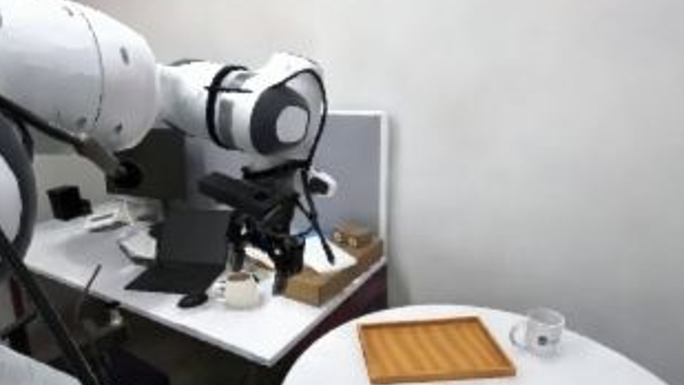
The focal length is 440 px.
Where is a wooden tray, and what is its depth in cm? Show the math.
Location: (399, 350)
Opposite edges: (367, 352), (490, 344)
Span in the image = sqrt((490 - 367)^2 + (352 - 344)^2) = 123 px
Physical span: about 33.0 cm
Distance from the camera = focal length * physical span / span in the image = 440 * 33.0 / 123 = 118.0 cm
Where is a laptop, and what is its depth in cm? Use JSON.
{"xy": [187, 251], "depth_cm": 177.6}
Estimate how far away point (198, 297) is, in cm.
146.4
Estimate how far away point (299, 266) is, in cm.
65.1
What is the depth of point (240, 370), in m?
2.278
